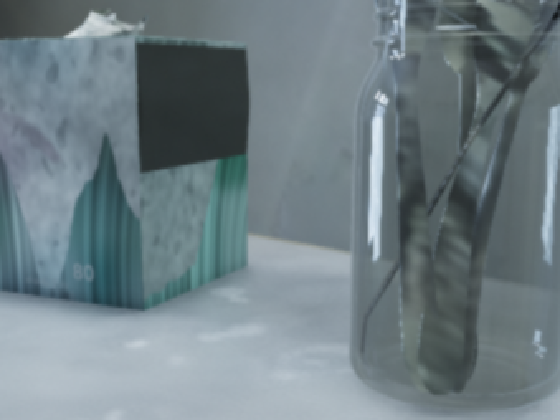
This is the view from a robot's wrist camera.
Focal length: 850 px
Input: If I'm looking through this camera, how far away is the clear glass cutlery jar at (453,336)? I need it in metres. Round it.
Output: roughly 0.27 metres
Input: Point (66,45) or point (276,283): which one is farther away from the camera?
Output: point (276,283)
Input: So how far away from us is point (230,197) in this picture? I need it in metres. Round it.
Output: roughly 0.48 metres
Input: how far is point (66,45) from the clear glass cutlery jar at (453,336) in real life
I need it in metres. Round it.
Output: roughly 0.23 metres
Input: What distance is point (70,52) from the camera at? I need it in metres. Round it.
Output: roughly 0.40 metres
Input: What's the camera's distance to point (222,136)? I need it in metres. Round it.
Output: roughly 0.46 metres
